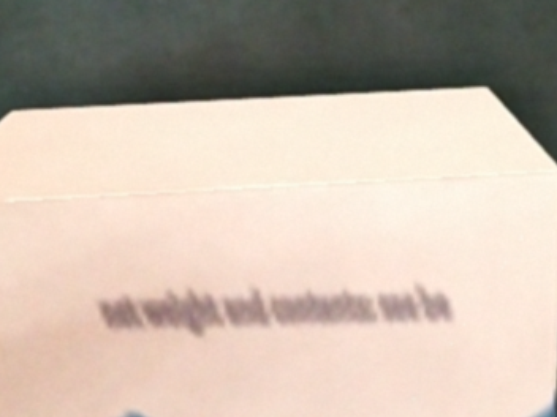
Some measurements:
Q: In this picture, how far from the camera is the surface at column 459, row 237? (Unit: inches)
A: 3.7 inches
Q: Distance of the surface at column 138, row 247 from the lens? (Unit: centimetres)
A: 9.4 centimetres
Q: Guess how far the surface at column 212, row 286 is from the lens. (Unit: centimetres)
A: 9.5 centimetres
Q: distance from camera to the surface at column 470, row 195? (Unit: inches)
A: 3.6 inches
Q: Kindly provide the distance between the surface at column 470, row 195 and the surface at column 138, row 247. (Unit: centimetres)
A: 2.9 centimetres
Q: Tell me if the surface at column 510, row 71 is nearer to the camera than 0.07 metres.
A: No
